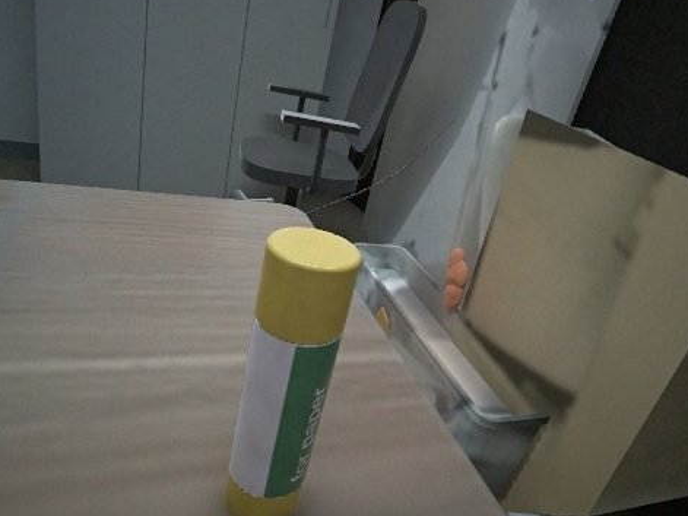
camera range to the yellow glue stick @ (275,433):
15.4 centimeters
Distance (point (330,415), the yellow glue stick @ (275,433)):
7.9 centimeters
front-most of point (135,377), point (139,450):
Point (139,450)
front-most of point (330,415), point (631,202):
Point (330,415)
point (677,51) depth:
131.2 centimeters
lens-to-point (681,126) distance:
127.9 centimeters
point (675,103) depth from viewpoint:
129.9 centimeters
